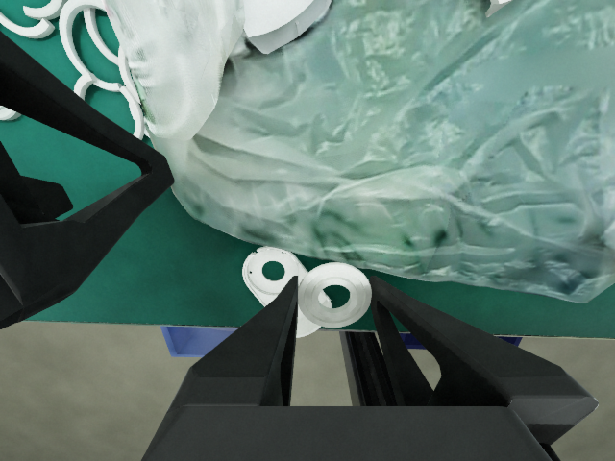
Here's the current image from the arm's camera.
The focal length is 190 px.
Give me the range from the camera to the white plastic component @ (332, 316). (Unit: centimetres) Roughly is fine. Answer: 12 cm.
Check if the spot at pixel (268, 414) is closer to camera than the white curved strip @ (91, 13). Write 1 for yes and 0 for no. Answer: 1
Given the spot at pixel (335, 240) and the spot at pixel (424, 386), return the one closer to the camera. Answer: The spot at pixel (424, 386).
Next: depth of the spot at pixel (380, 159) minus depth of the spot at pixel (312, 316). (Unit: centimetres) Roughly is fine. Answer: 2 cm.
Give me the range from the camera to the spot at pixel (449, 159). (Unit: centimetres) Roughly is fine. Answer: 14 cm.
